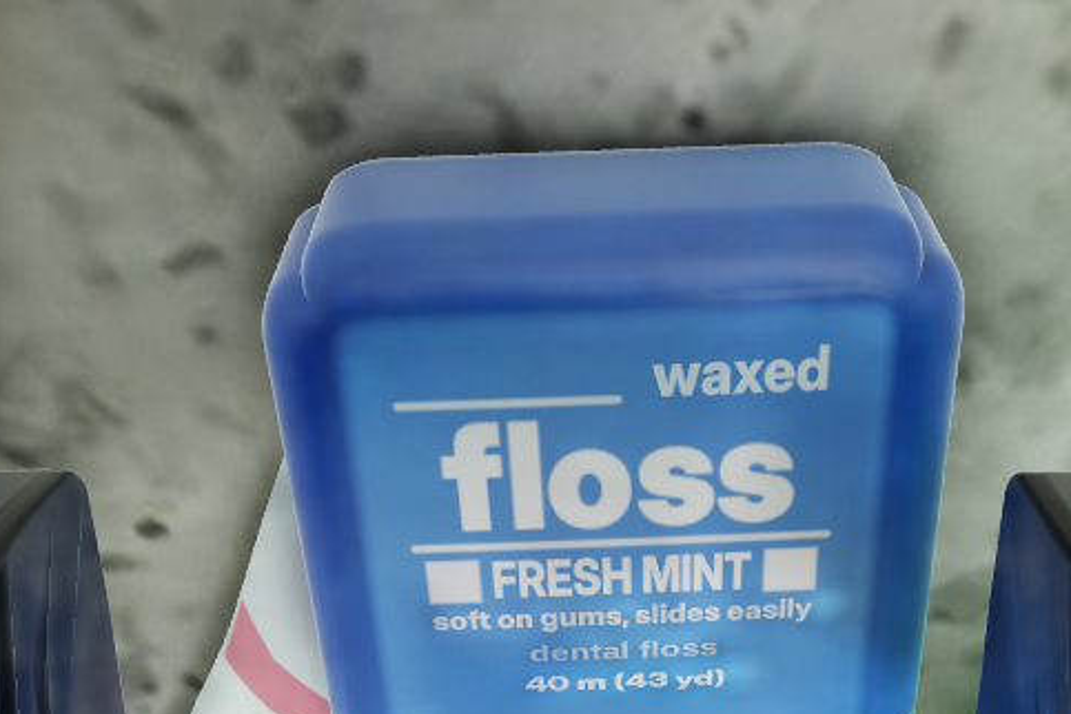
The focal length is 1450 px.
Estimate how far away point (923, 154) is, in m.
0.09
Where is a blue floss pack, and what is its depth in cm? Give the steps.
Location: (497, 455)
Edges: (297, 527), (940, 504)
Span in the image = √((940 - 297)² + (527 - 504)²) = 643 px
Physical span ≈ 3.9 cm
Depth = focal length × physical span / span in the image = 1450 × 3.9 / 643 = 8.8 cm
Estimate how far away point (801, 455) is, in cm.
8.5
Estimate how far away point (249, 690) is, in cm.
11.9
